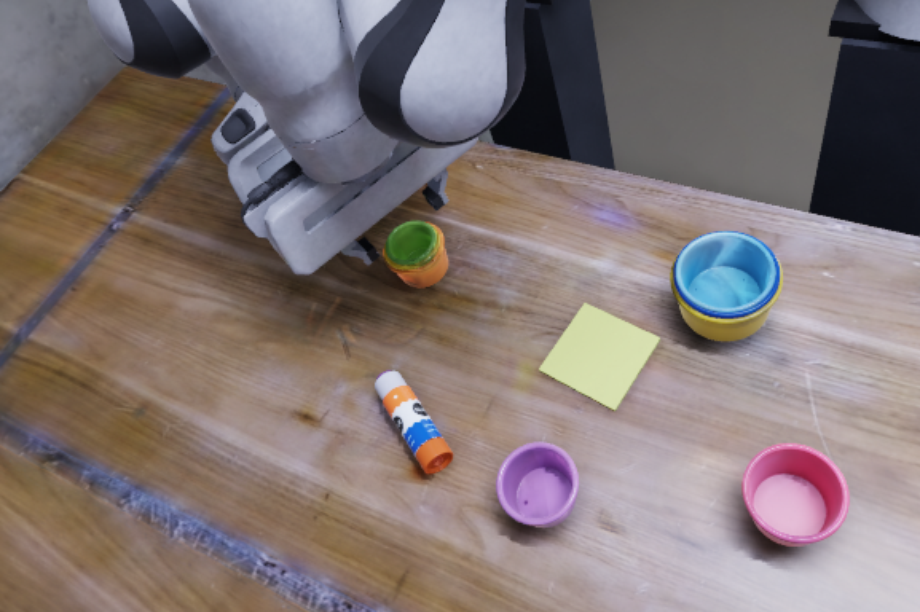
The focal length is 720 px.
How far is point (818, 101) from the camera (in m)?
1.854
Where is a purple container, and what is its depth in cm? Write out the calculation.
Pixel: (528, 478)
Edges: (528, 524), (546, 443)
Apparent span = √((546 - 528)² + (524 - 443)²) = 83 px
Real span ≈ 6.2 cm
Depth = focal length · real span / apparent span = 720 · 6.2 / 83 = 53.8 cm
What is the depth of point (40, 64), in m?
0.953
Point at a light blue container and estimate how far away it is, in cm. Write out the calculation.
Pixel: (734, 279)
Edges: (676, 272), (776, 272)
Apparent span = 776 - 676 = 100 px
Real span ≈ 7.8 cm
Depth = focal length · real span / apparent span = 720 · 7.8 / 100 = 56.2 cm
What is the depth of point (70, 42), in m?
0.978
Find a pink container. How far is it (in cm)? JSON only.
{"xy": [774, 482], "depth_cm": 53.8}
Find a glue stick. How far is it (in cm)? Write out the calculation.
Pixel: (388, 386)
Edges: (381, 373), (443, 469)
Apparent span = √((443 - 381)² + (469 - 373)²) = 114 px
Real span ≈ 10.1 cm
Depth = focal length · real span / apparent span = 720 · 10.1 / 114 = 63.8 cm
